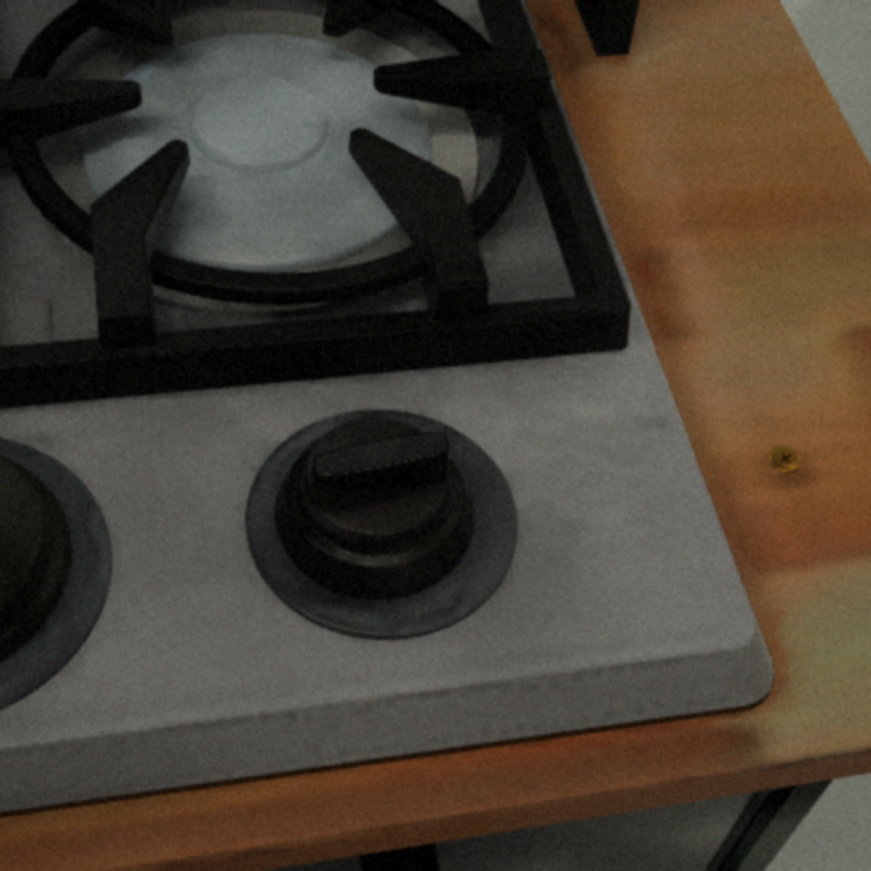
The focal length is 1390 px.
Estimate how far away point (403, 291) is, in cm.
29.6
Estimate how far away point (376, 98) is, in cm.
32.2
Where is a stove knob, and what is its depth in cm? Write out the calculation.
Position in the image: (407, 510)
Edge pixels: (283, 549), (460, 474)
Span in pixels = √((460 - 283)² + (549 - 474)²) = 192 px
Real span ≈ 3.5 cm
Depth = focal length × real span / span in pixels = 1390 × 3.5 / 192 = 25.3 cm
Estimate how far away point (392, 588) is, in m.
0.246
